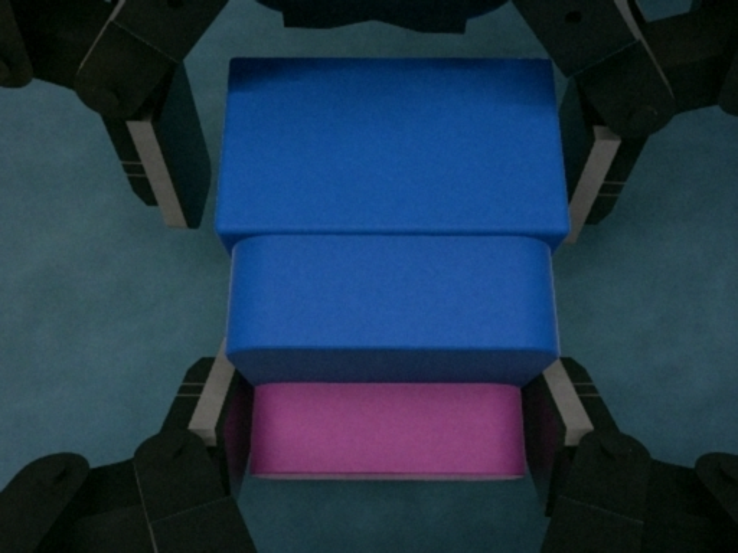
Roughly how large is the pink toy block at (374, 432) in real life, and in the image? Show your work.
Actual size ≈ 5.6 cm
Opposite edges: (252, 432), (523, 432)
Size in the image = 523 - 252 = 271 px
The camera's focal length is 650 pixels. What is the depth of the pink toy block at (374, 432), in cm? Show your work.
Distance from the camera = focal length × actual size / size in the image = 650 × 5.6 / 271 = 13.4 cm
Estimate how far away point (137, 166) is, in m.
0.146
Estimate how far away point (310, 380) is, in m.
0.134
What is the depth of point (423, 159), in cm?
11.7
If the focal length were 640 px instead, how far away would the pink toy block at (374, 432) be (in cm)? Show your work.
Distance from the camera = focal length × actual size / size in the image = 640 × 5.6 / 271 = 13.2 cm
